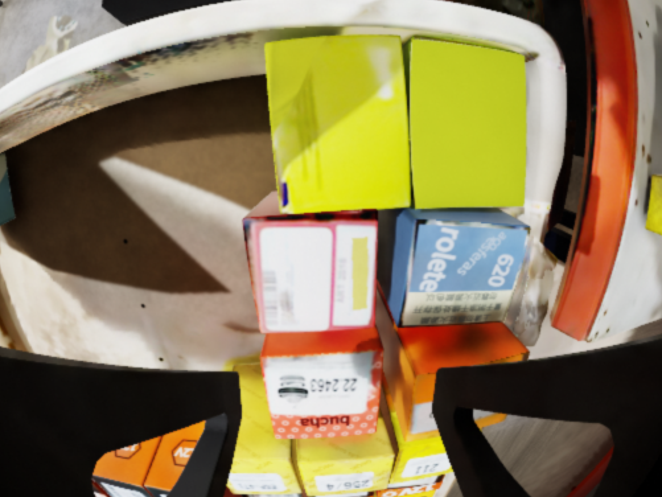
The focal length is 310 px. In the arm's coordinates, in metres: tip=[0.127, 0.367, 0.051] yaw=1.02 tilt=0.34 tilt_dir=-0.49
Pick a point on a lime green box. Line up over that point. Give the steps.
Lime green box: pixel (346, 168)
Spot straight below the gripper: (326, 295)
Offset right in the image ≈ 0.008 m
Offset up in the image ≈ 0.054 m
Image right, in the arm's axes = (cos(yaw), sin(yaw)) = (cos(1.02), sin(1.02)) = (0.523, 0.852)
Image up, in the arm's axes = (-sin(yaw), cos(yaw)) = (-0.852, 0.523)
Move = offset right * image right + offset up * image up = 0.008 * (0.523, 0.852) + 0.054 * (-0.852, 0.523) = (-0.042, 0.035) m
Target = tip + move = (0.127, 0.367) + (-0.042, 0.035) = (0.085, 0.402) m
Length of the move = sqrt((-0.042)^2 + 0.035^2) = 0.055 m
Lined up already (within 0.02 m)? 0.055 >= 0.02, so no
